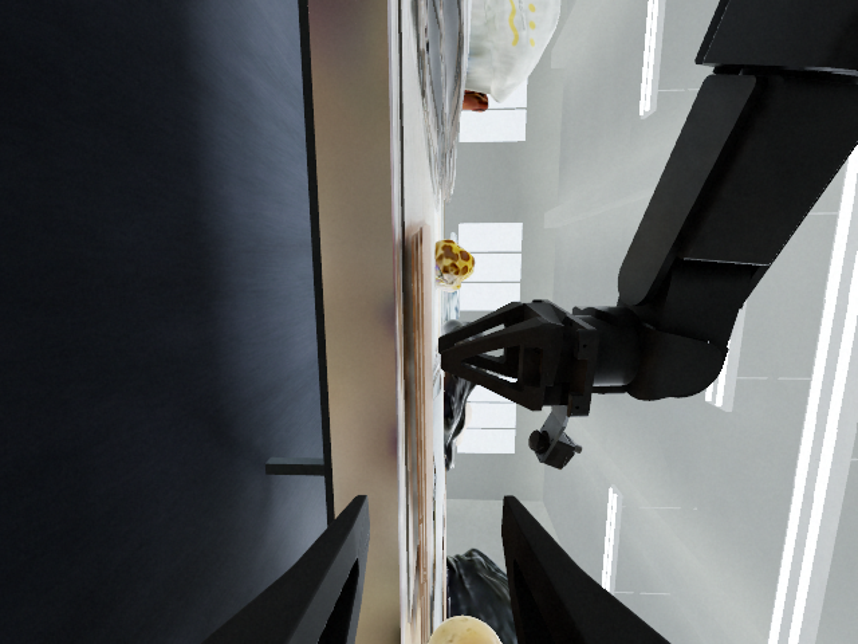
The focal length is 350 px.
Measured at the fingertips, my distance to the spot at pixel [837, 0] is 0.27 metres.
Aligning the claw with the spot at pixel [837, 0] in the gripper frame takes 0.17 metres to the right and 0.17 metres up.
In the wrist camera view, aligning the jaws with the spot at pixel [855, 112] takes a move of 0.22 metres to the right and 0.13 metres up.
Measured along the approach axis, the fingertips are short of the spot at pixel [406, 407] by 0.04 metres.
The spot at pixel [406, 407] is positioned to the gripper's left.
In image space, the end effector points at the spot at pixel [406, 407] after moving up.
